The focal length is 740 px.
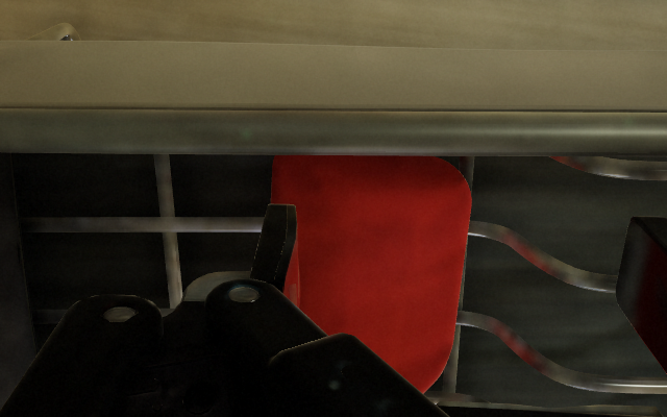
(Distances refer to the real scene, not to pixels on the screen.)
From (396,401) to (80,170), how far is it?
17.2 centimetres

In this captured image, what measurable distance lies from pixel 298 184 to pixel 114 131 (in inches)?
3.06

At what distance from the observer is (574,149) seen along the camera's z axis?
12.7cm

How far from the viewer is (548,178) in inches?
9.22

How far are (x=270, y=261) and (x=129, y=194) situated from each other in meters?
0.115

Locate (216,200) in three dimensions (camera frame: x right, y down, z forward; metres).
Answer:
(-0.037, -0.002, 0.236)

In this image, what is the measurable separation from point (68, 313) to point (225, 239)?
0.428ft

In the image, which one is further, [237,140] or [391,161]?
[391,161]

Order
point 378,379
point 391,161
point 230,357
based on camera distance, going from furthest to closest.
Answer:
point 391,161, point 230,357, point 378,379

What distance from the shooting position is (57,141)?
12.8 cm

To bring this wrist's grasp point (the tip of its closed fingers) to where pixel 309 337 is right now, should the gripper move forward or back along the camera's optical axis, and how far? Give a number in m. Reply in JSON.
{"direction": "back", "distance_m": 0.065}

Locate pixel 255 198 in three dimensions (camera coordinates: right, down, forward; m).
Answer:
(-0.025, -0.003, 0.236)

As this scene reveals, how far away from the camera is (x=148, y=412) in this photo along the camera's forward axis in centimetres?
11.2

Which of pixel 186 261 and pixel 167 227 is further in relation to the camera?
pixel 186 261

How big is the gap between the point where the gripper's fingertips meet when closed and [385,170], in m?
0.035

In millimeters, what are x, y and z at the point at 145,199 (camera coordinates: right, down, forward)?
(-60, -3, 235)

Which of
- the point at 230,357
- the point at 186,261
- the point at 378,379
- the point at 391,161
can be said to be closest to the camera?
the point at 378,379

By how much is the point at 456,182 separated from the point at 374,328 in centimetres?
4.9

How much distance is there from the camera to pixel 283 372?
0.095 m

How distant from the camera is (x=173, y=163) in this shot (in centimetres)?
23.1

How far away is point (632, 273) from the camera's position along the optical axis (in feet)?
0.520

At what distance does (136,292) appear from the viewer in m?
0.245

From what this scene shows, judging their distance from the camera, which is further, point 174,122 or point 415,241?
point 415,241

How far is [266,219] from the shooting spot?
0.150 meters

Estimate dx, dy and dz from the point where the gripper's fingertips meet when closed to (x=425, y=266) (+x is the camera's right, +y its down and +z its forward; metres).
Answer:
(-0.002, 0.011, 0.038)

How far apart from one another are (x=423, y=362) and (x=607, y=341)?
75 mm

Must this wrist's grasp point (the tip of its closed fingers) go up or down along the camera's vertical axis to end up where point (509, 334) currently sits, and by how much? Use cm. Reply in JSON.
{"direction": "down", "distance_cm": 3.1}
